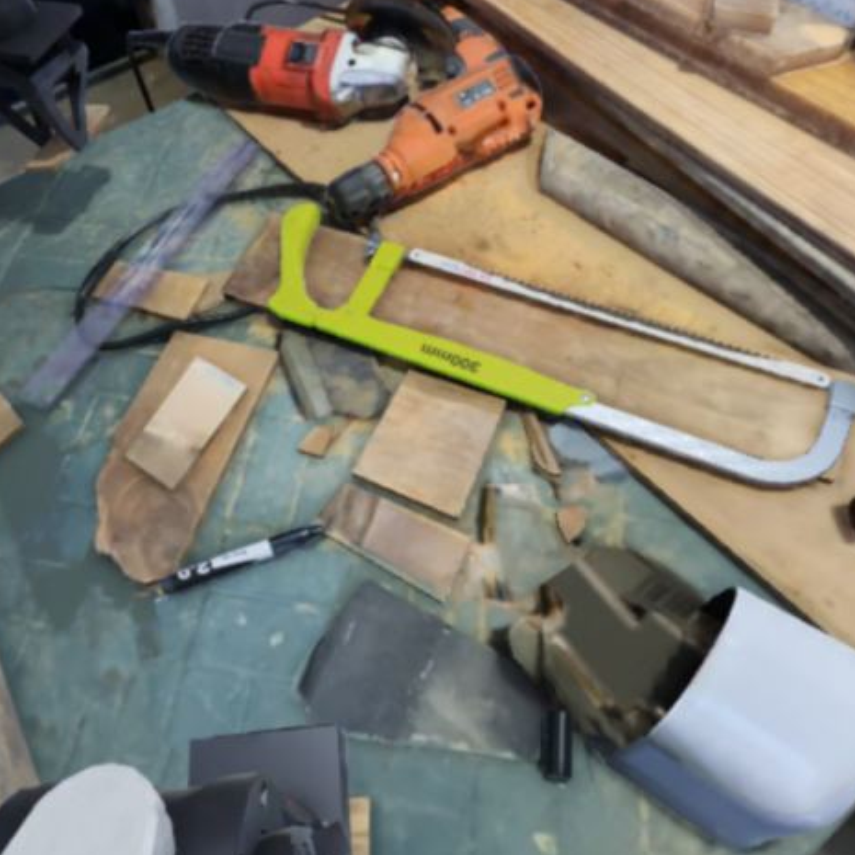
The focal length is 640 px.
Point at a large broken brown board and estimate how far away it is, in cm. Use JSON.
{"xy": [162, 537], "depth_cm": 43.9}
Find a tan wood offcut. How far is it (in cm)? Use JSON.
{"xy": [438, 449], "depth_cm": 45.3}
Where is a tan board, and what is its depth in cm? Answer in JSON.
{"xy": [795, 39], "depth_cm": 47.9}
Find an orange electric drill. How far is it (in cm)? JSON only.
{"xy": [423, 133], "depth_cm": 55.1}
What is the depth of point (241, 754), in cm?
27.6
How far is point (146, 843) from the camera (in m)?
0.124
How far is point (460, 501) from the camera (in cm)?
43.2
